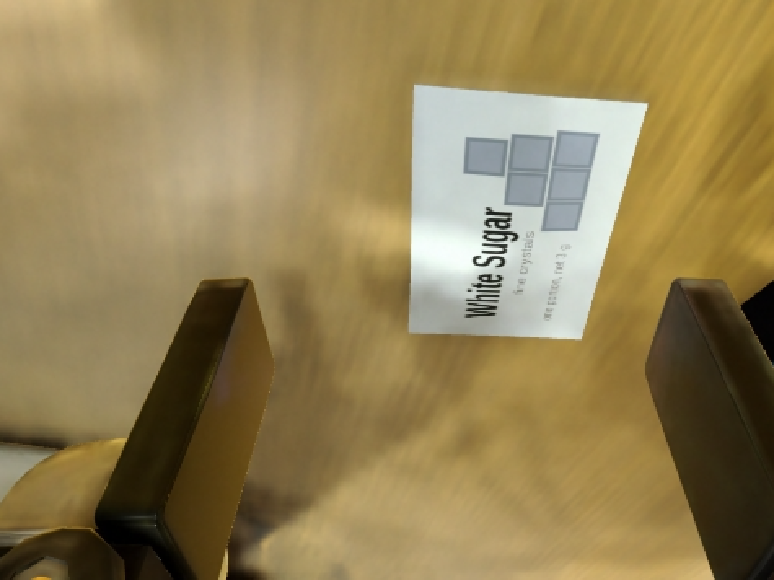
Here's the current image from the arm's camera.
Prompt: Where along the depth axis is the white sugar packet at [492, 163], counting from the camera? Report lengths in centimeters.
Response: 9.8 centimeters

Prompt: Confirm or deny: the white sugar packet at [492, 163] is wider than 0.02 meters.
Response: yep

